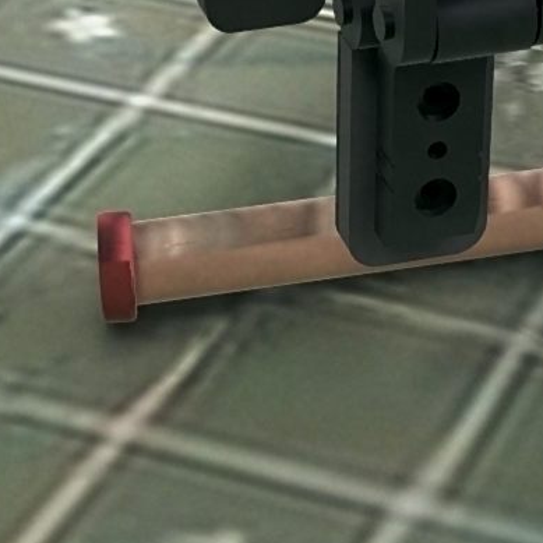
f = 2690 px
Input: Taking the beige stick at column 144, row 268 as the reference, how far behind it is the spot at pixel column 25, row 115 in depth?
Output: 71 millimeters
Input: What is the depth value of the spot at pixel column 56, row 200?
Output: 482 millimeters
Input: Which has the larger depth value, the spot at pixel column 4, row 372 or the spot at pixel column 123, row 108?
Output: The spot at pixel column 123, row 108
